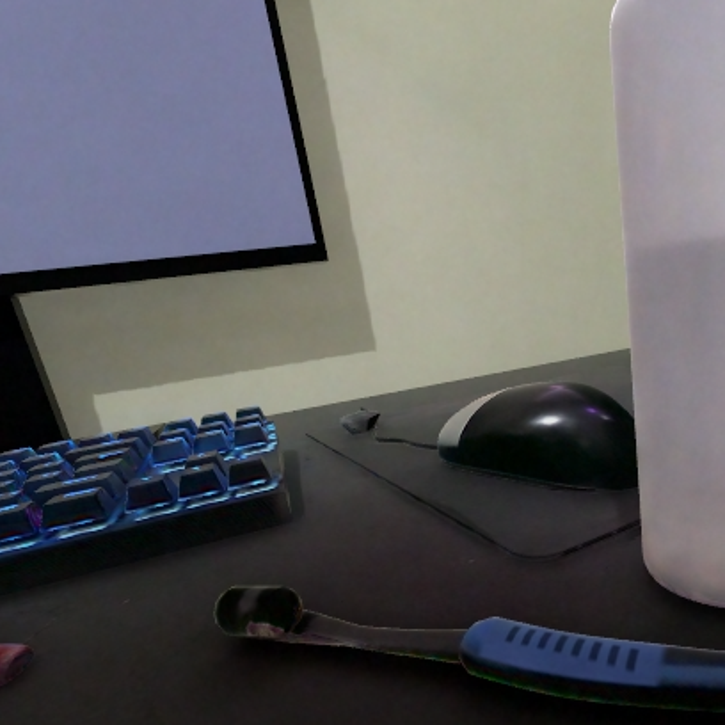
Operator: Along the viewing direction, how far away is the point at <89, 217>? Answer in centimeters.
Robot: 49
Operator: What is the depth value of the point at <317, 592>? Answer in centimeters.
Robot: 16
Operator: What's the z-distance of the point at <265, 267> from the camera? Answer in centimeters.
Robot: 50
